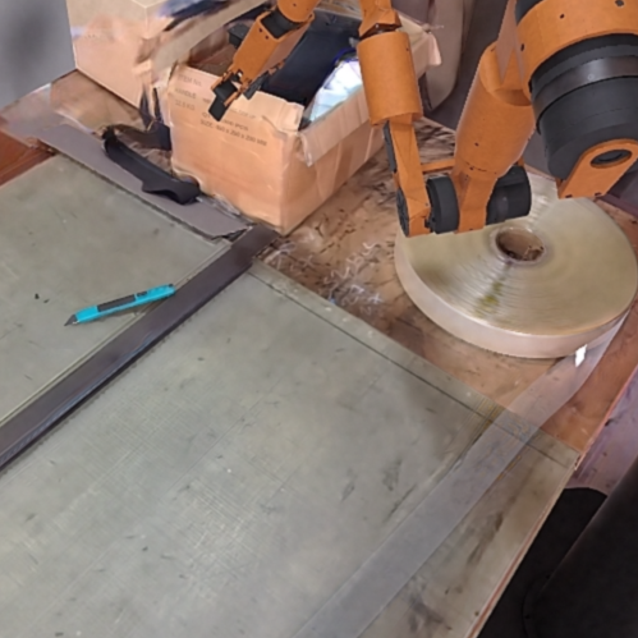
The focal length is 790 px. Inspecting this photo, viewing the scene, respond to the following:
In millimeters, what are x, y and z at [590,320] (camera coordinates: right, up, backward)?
(412, -2, -1206)

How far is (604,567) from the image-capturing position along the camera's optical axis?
1104mm

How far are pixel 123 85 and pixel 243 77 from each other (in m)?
0.607

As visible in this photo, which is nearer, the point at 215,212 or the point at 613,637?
the point at 613,637

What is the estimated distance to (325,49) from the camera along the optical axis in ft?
4.416

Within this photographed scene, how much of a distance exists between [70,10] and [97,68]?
0.379 feet

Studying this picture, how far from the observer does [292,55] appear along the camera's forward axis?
131.2 cm

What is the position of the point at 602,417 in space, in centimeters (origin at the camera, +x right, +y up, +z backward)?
(41.2, -14.3, -115.2)

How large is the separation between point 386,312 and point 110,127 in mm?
669

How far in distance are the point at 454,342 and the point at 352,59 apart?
1.762ft

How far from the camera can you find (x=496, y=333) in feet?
3.888

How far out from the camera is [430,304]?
4.041ft

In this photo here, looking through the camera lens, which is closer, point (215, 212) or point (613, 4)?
point (613, 4)

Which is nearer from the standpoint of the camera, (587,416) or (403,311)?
(587,416)

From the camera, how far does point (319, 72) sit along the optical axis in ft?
4.319

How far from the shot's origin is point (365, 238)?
53.68 inches

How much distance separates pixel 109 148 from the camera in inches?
56.35
